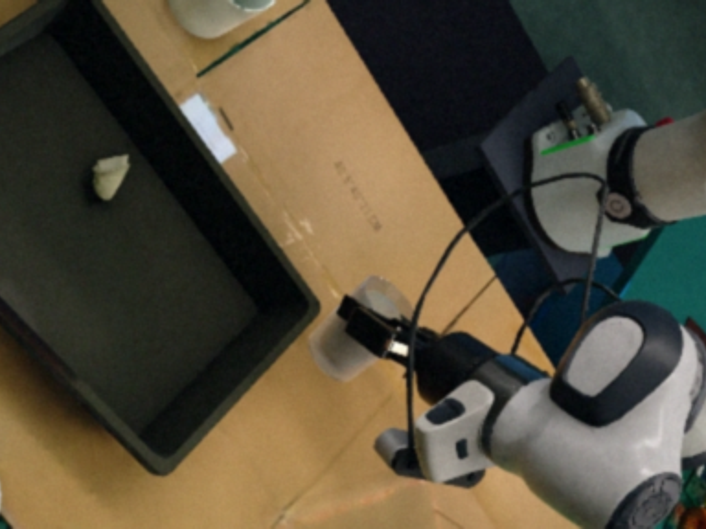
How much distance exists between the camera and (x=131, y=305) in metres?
0.969

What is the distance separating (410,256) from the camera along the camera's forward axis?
1194 mm

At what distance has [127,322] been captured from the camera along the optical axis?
96.5cm

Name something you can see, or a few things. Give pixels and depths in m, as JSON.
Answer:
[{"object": "black bin", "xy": [116, 316], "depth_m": 0.959}, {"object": "off-white curved scrap", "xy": [105, 173], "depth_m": 0.921}]

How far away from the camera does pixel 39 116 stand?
0.938m

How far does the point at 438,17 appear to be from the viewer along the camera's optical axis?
2327mm

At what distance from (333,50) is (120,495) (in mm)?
533

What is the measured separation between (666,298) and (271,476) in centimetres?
88.0

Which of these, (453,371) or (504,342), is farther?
(504,342)

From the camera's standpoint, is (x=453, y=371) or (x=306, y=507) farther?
(x=306, y=507)

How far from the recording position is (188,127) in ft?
3.111

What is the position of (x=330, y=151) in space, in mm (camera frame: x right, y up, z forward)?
(-25, 124, 1141)

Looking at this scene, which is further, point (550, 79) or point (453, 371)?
point (550, 79)

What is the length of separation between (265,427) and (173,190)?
0.832ft

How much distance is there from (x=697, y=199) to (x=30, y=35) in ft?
2.325

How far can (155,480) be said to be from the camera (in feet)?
3.173

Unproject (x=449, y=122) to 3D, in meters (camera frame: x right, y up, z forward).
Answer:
(0.213, 0.315, 2.308)

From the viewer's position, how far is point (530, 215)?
4.245 feet
